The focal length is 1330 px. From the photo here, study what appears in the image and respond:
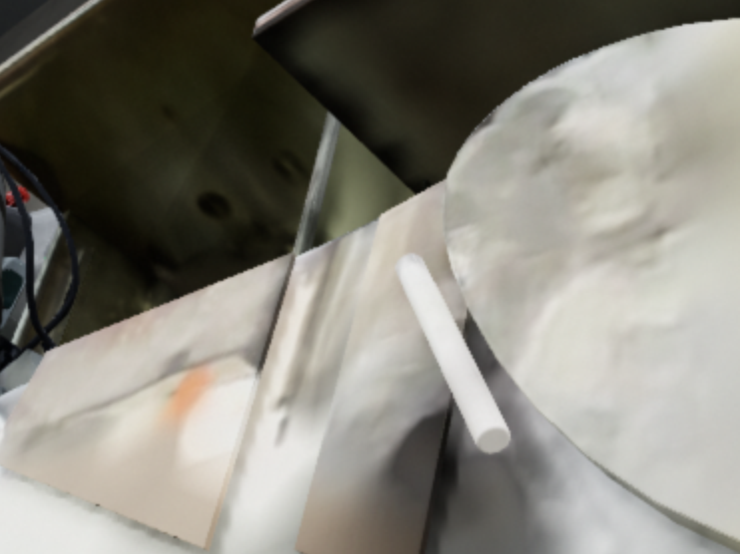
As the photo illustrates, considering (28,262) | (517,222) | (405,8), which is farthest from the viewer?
(28,262)

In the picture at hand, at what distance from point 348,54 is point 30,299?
0.253 metres

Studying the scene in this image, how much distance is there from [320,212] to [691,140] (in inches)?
23.61

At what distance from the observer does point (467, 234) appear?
0.367 meters

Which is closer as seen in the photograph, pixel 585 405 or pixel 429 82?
pixel 585 405

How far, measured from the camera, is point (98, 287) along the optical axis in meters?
1.217

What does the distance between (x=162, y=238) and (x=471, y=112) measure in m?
0.503

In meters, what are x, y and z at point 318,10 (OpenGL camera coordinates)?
(-0.030, 0.152, -0.763)

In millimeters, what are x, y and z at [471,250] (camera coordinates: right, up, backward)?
(27, 7, -361)

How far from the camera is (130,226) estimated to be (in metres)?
1.228

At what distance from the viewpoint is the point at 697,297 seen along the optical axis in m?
0.293

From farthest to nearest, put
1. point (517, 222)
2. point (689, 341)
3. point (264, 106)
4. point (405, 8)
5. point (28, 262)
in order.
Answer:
point (264, 106)
point (28, 262)
point (405, 8)
point (517, 222)
point (689, 341)

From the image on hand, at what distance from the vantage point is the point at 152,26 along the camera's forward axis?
1042 mm

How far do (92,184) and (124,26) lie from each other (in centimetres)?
19.3

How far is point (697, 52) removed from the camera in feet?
1.135

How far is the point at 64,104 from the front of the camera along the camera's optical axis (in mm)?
1121

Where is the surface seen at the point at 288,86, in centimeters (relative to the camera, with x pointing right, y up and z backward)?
(-6.6, 15.3, -106.9)

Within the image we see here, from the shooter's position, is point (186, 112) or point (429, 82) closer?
point (429, 82)

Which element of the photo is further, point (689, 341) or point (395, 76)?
point (395, 76)

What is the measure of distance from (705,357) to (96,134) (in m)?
0.925

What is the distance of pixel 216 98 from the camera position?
42.93 inches

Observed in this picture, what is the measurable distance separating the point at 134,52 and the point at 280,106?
0.125 metres

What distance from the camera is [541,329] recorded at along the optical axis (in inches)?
12.66
